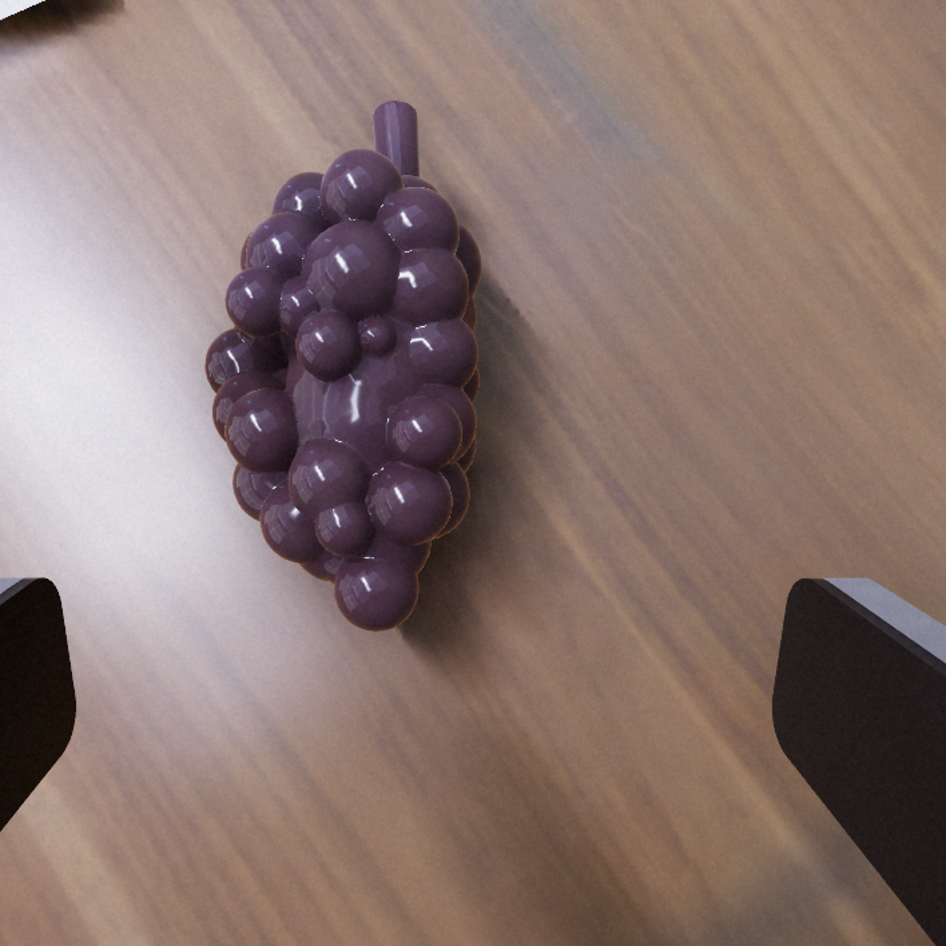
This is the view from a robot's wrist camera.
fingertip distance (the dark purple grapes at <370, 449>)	3.5 inches
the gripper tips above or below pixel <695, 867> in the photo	above
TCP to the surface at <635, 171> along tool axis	6.8 inches
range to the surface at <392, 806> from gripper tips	5.4 inches
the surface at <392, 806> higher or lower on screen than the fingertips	lower
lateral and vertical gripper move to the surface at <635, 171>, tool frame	right by 2.7 inches and up by 3.2 inches
